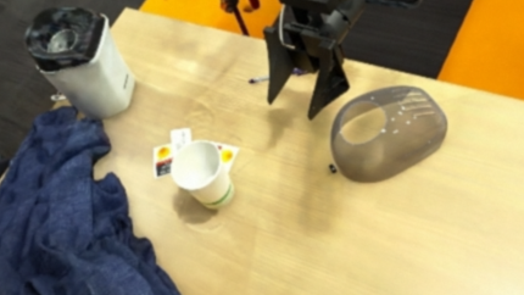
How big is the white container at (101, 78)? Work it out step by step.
True size: about 25.2 cm
Edge pixels: (53, 7), (108, 117)
Size in the image = sqrt((108 - 53)^2 + (117 - 7)^2) = 123 px
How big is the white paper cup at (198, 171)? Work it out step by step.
True size: about 12.1 cm
Edge pixels: (188, 144), (212, 208)
Size in the image = sqrt((212 - 188)^2 + (208 - 144)^2) = 68 px
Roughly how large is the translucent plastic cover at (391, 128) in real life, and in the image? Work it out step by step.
True size: about 18.4 cm
Edge pixels: (332, 158), (438, 105)
Size in the image = sqrt((438 - 332)^2 + (158 - 105)^2) = 119 px
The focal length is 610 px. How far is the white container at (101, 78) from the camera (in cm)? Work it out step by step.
Depth = focal length * true size / size in the image = 610 * 25.2 / 123 = 125.0 cm
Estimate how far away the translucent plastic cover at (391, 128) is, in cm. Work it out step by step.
Depth = focal length * true size / size in the image = 610 * 18.4 / 119 = 94.3 cm
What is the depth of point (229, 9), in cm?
135.0
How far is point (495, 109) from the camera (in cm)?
97.6
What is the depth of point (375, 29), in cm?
207.6
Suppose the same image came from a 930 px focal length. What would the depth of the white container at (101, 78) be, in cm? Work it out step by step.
Depth = focal length * true size / size in the image = 930 * 25.2 / 123 = 190.5 cm
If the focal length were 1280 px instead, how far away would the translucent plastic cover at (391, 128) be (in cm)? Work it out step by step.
Depth = focal length * true size / size in the image = 1280 * 18.4 / 119 = 197.9 cm
